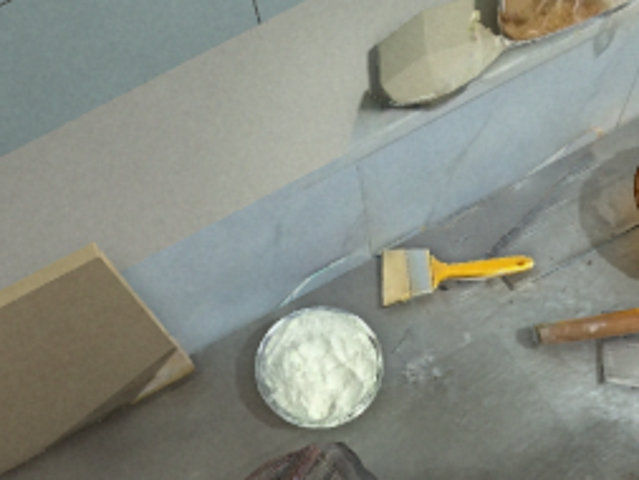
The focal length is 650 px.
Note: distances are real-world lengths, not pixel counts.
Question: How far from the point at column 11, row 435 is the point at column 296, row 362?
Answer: 36.4 cm.

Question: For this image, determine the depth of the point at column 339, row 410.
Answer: 78.3 cm.

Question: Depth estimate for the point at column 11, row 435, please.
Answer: 75.9 cm.

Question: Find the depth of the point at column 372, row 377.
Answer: 80.1 cm.

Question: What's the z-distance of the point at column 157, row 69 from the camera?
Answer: 80.3 cm.

